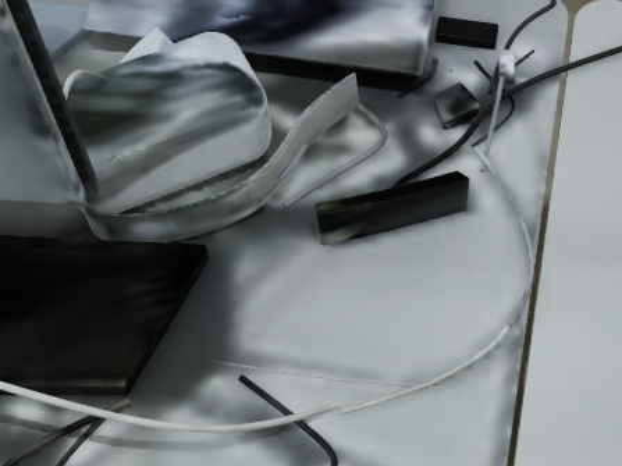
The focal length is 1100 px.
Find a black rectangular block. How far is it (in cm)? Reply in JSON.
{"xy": [454, 32], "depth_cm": 102.3}
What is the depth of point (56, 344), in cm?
82.9
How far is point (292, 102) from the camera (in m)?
0.989
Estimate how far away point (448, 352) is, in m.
0.860
